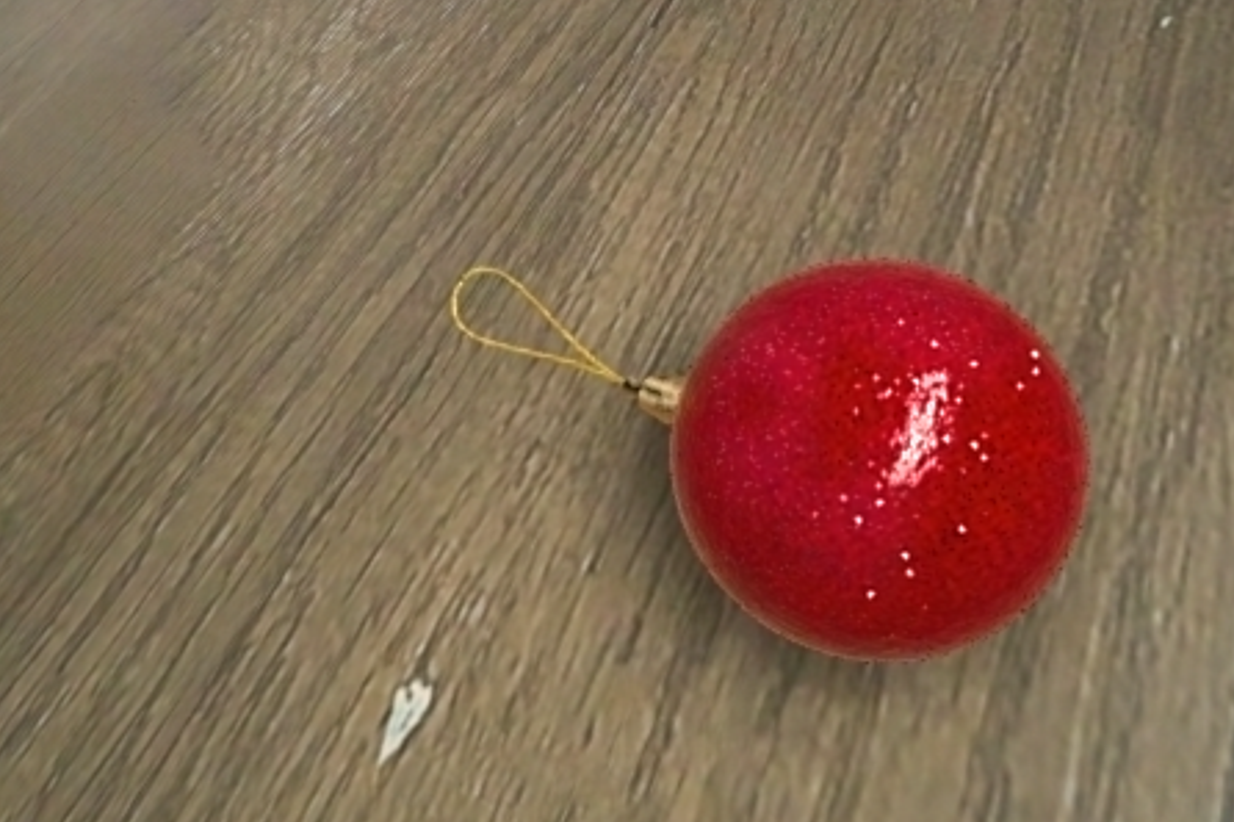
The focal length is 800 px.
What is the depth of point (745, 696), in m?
0.101
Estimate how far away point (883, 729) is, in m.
0.095
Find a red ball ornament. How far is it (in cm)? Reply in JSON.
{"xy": [928, 405], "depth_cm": 6.9}
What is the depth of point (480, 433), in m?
0.134
